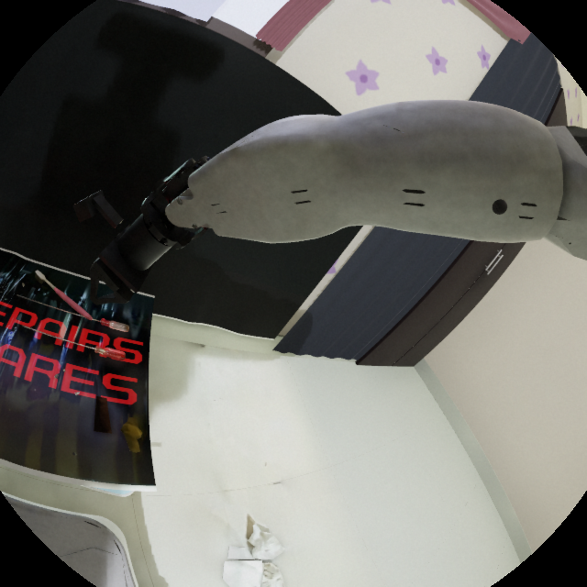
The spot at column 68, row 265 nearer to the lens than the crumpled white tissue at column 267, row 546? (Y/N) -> N
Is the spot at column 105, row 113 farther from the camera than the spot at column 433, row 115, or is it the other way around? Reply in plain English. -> The spot at column 105, row 113 lies farther out.
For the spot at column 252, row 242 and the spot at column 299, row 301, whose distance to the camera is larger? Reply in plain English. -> The spot at column 299, row 301, I'd say.
